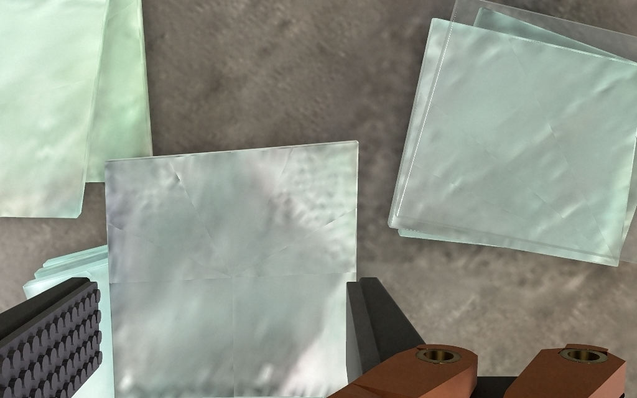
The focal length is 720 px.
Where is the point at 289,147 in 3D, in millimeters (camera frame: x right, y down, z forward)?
(-7, -13, 180)

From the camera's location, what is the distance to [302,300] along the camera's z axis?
0.611ft

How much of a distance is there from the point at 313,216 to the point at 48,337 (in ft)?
0.237

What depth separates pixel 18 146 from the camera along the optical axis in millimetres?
196

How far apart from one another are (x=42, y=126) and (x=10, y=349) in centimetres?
9.0

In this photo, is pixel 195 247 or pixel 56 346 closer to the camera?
pixel 56 346

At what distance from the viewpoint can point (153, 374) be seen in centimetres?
19.0

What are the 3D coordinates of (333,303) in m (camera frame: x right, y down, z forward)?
(0.004, 0.027, 0.186)

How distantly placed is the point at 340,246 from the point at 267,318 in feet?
0.088

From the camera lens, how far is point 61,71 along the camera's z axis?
0.189 m

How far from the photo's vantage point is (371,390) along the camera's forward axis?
8.3cm

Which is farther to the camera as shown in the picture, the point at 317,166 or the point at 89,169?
the point at 89,169

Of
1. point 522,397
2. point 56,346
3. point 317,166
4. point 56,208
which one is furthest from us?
point 56,208

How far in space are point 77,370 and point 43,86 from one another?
7.9cm

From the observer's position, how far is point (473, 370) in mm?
93

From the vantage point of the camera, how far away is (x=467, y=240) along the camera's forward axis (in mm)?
207

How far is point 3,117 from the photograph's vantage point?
0.633 feet
